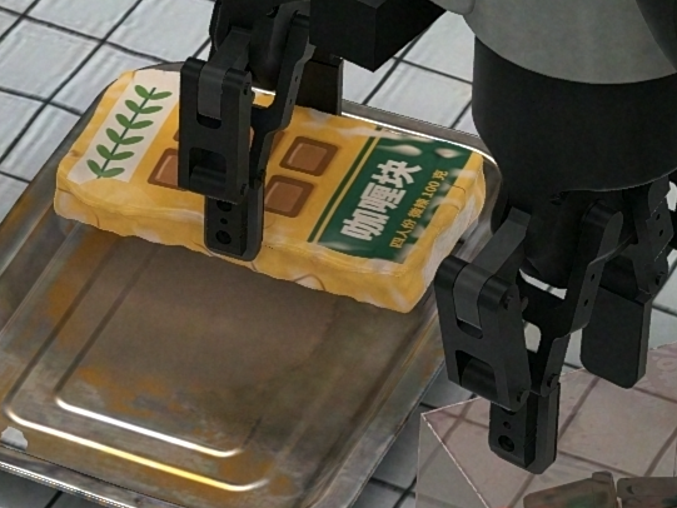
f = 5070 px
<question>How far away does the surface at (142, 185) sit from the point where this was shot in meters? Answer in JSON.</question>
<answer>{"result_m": 1.97}</answer>
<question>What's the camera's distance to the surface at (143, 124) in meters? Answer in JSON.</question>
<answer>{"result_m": 2.00}</answer>
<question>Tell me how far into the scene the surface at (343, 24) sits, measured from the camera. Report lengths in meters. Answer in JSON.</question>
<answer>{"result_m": 1.58}</answer>
